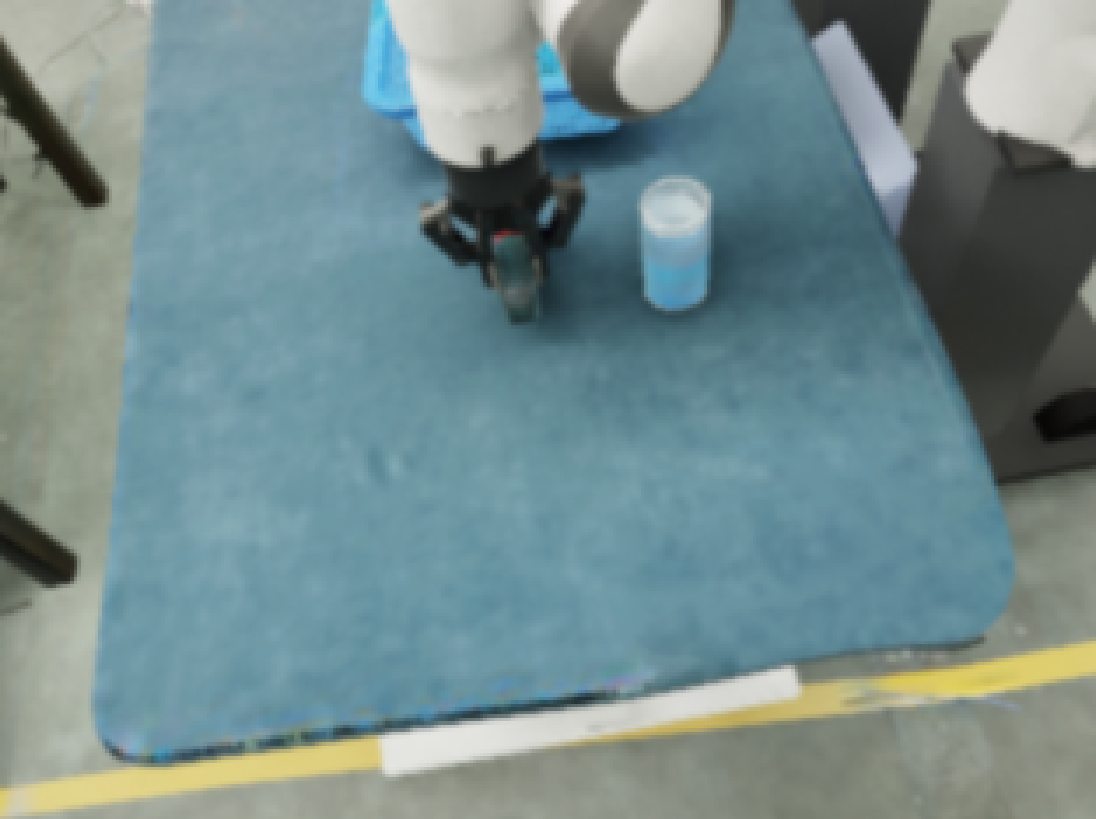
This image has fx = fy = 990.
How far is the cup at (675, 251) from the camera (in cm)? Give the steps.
Actual size: about 10.9 cm
Endpoints: (675, 178), (675, 310)
Apparent size = 310 - 178 = 132 px
Distance from the camera = focal length * actual size / apparent size = 990 * 10.9 / 132 = 81.8 cm
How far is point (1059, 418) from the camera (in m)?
1.408
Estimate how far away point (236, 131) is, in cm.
106.6
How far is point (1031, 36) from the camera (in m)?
0.805
